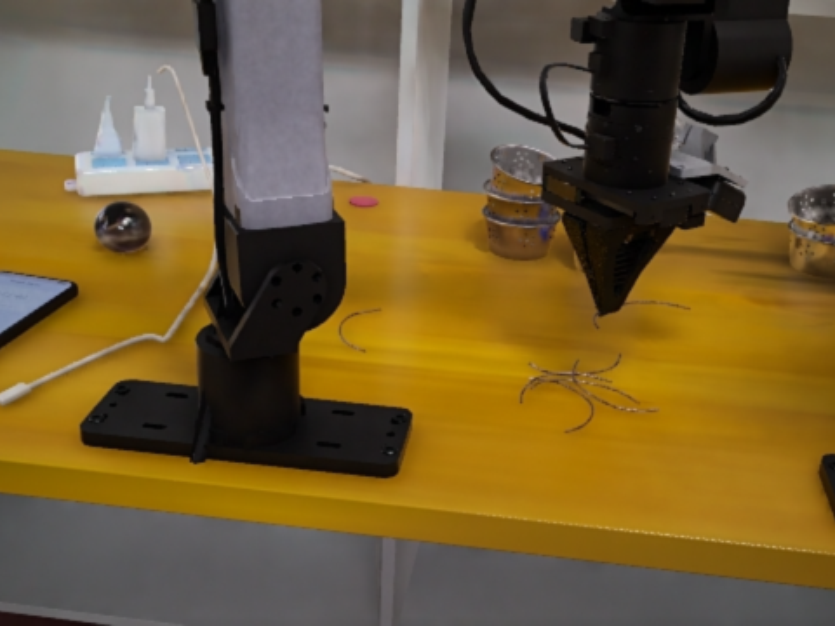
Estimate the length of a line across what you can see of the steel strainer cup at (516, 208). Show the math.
Real size ≈ 6.2 cm
Edge pixels: (487, 197), (549, 222)
Size in pixels = √((549 − 487)² + (222 − 197)²) = 67 px
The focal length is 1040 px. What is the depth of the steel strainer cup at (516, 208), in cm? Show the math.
Depth = focal length × real size / size in pixels = 1040 × 6.2 / 67 = 96.2 cm
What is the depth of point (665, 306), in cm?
88.7
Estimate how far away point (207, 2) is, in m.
0.538
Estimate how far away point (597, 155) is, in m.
0.664
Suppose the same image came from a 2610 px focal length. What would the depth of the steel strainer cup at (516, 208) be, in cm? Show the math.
Depth = focal length × real size / size in pixels = 2610 × 6.2 / 67 = 241.5 cm
